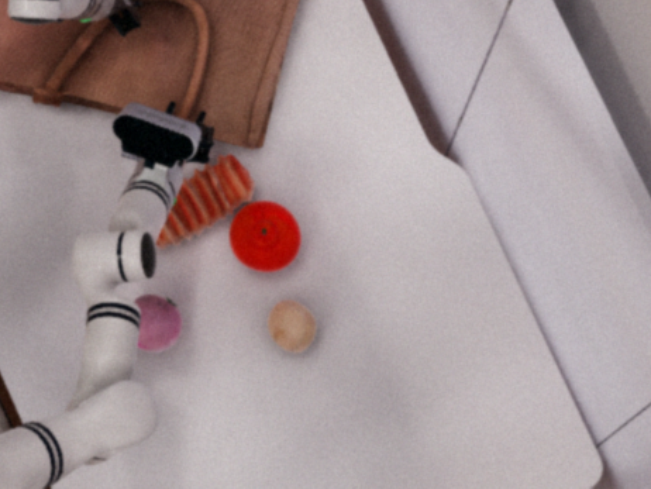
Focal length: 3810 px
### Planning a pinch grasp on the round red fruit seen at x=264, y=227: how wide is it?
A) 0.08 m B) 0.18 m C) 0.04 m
A)

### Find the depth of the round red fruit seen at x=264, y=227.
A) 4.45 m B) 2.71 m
A)

